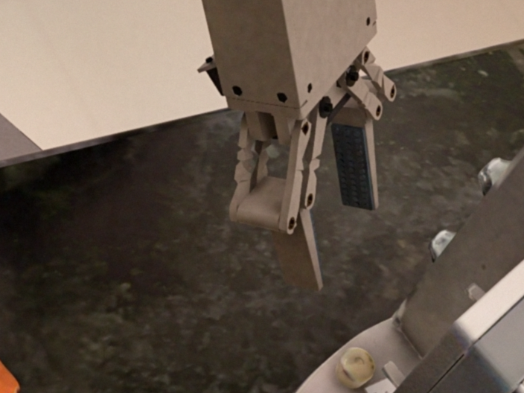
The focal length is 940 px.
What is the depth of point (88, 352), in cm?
58.1
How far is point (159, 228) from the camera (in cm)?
64.8
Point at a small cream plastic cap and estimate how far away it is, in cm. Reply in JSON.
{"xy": [350, 376], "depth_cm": 55.9}
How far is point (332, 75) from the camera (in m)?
0.43
